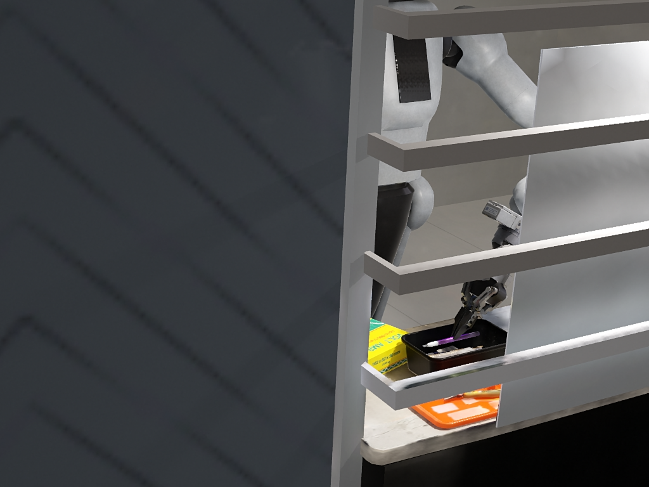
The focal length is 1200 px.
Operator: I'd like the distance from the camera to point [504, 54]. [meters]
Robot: 2.55 metres
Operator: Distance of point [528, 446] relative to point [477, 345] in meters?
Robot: 0.25 metres
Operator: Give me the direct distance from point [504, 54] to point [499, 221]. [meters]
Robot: 0.56 metres
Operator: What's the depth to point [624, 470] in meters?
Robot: 2.24 metres
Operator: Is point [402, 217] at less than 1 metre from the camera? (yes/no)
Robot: No
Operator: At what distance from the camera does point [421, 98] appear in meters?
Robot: 2.44 metres
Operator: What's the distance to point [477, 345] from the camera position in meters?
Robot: 2.26 metres
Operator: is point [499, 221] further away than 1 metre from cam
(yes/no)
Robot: Yes
